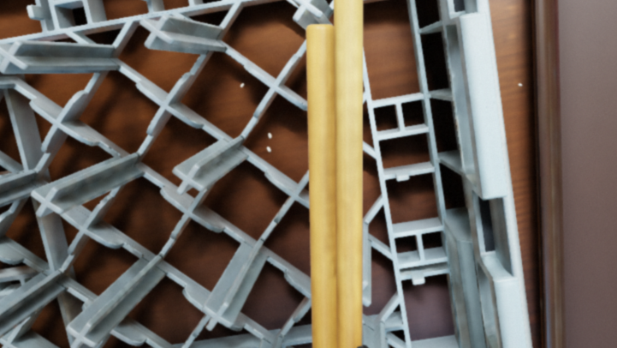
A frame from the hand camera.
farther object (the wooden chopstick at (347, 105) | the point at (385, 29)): The point at (385, 29).
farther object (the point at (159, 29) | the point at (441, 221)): The point at (441, 221).
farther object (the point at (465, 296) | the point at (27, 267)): The point at (27, 267).
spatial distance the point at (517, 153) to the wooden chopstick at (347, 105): 0.17 metres.
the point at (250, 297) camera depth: 0.32 metres.
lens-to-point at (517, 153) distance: 0.29 metres.
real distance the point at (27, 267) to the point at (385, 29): 0.23 metres.
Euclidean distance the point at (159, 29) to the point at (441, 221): 0.16 metres.
